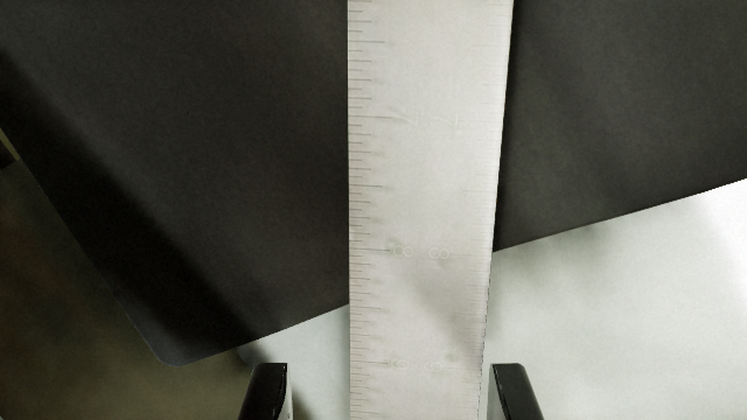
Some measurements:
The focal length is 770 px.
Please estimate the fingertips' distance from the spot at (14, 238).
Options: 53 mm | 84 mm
84 mm

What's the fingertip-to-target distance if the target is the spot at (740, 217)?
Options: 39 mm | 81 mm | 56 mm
81 mm

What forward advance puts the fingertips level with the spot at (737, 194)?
8 mm

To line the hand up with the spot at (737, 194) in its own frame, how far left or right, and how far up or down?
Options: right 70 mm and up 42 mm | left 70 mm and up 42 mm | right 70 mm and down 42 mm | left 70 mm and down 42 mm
right 70 mm and up 42 mm

